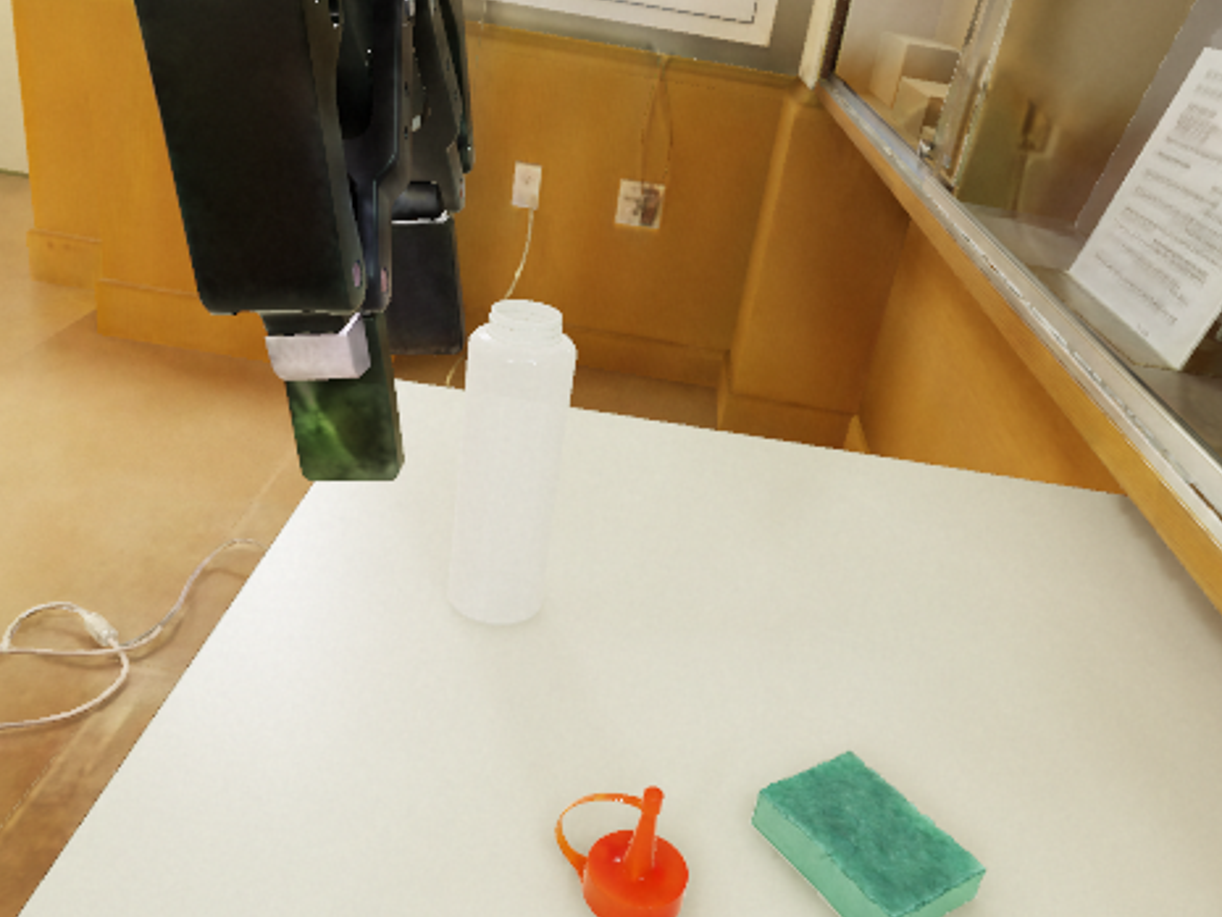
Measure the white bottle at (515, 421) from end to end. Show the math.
Actual size: about 17.1 cm
Edge pixels: (498, 625), (526, 299)
Apparent size = sqrt((526 - 498)^2 + (625 - 299)^2) = 327 px
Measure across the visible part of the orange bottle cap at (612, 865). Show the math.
Actual size: about 4.0 cm
Edge pixels: (578, 876), (673, 846)
Apparent size = sqrt((673 - 578)^2 + (876 - 846)^2) = 100 px
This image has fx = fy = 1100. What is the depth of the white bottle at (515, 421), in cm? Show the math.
Depth = focal length * actual size / apparent size = 1100 * 17.1 / 327 = 57.5 cm
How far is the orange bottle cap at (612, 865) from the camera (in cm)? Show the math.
Depth = focal length * actual size / apparent size = 1100 * 4.0 / 100 = 44.0 cm
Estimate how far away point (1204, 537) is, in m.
0.592
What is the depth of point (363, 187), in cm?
21.6
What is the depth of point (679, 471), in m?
0.794
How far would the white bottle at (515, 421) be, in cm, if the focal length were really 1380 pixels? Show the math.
Depth = focal length * actual size / apparent size = 1380 * 17.1 / 327 = 72.2 cm
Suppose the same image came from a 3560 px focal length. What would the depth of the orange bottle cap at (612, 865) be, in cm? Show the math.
Depth = focal length * actual size / apparent size = 3560 * 4.0 / 100 = 142.4 cm
